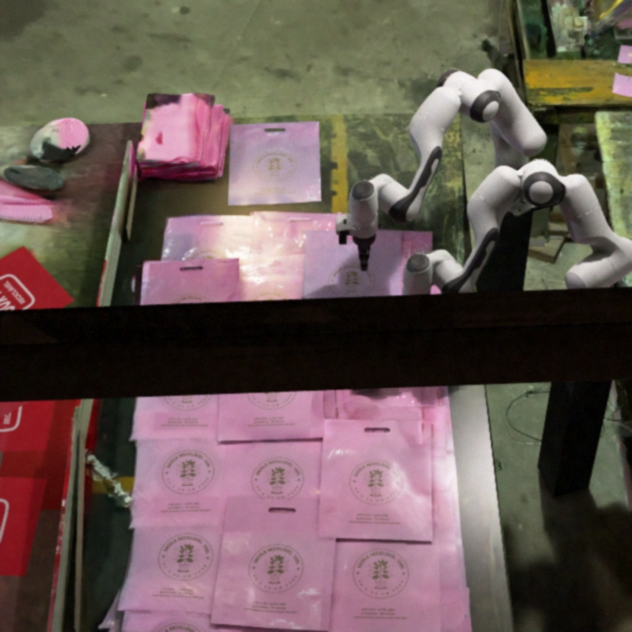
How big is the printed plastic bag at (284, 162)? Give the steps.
Actual size ≈ 32.4 cm
Edge pixels: (229, 165), (319, 161)
Size in pixels = sqrt((319 - 229)^2 + (165 - 161)^2) = 90 px
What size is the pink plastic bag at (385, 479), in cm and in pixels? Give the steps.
Actual size ≈ 32.4 cm
Edge pixels: (321, 478), (431, 481)
Size in pixels = sqrt((431 - 321)^2 + (481 - 478)^2) = 110 px
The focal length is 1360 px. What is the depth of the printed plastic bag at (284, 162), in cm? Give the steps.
Distance from the camera = focal length * actual size / size in pixels = 1360 * 32.4 / 90 = 489.6 cm
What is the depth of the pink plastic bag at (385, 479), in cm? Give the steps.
Distance from the camera = focal length * actual size / size in pixels = 1360 * 32.4 / 110 = 400.6 cm
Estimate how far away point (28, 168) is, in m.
4.880
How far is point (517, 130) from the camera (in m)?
4.358
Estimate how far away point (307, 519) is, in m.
3.938
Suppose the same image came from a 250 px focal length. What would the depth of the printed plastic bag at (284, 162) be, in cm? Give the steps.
Distance from the camera = focal length * actual size / size in pixels = 250 * 32.4 / 90 = 90.0 cm
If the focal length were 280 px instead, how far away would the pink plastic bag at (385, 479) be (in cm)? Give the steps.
Distance from the camera = focal length * actual size / size in pixels = 280 * 32.4 / 110 = 82.5 cm
